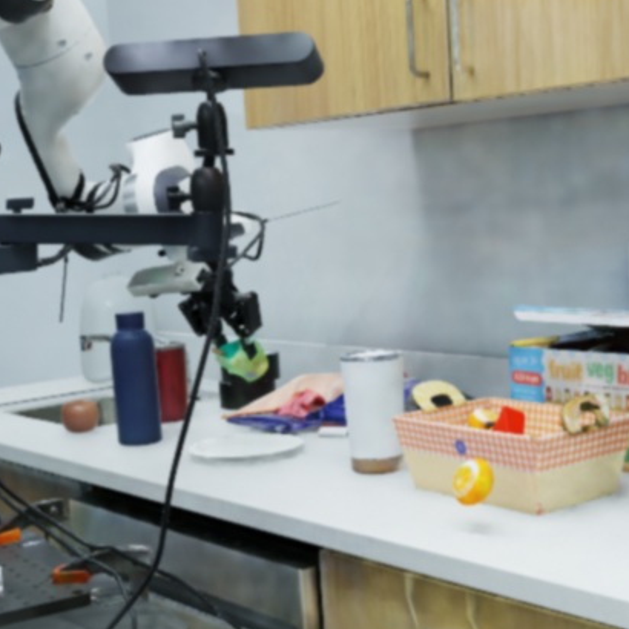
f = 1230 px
Input: Tell me the distance between the navy blue water bottle near 129,385 and the checkered basket near 425,439. [centimetres]
Output: approx 64 centimeters
Input: Compute the depth of the navy blue water bottle near 129,385 in camera coordinates. [centimetres]
Output: Its depth is about 201 centimeters.
Input: From the camera, how far is the checkered basket near 425,439, in centimetres?
Output: Depth: 154 centimeters.
Input: Need depth of the spot at 97,269 from the camera. [centimetres]
Output: I'd say 363 centimeters.
Input: In this image, which is closer: the spot at 424,0 or the spot at 270,418?
Output: Looks like the spot at 424,0.
Input: From the spot at 270,418, how far is the spot at 31,559, in centimetres?
Output: They're about 79 centimeters apart.
Input: Estimate the camera's range to the spot at 82,246. [centimetres]
Output: Roughly 168 centimeters from the viewpoint.
Input: Less than 300 centimeters between the lens and the spot at 353,75?
Output: Yes.
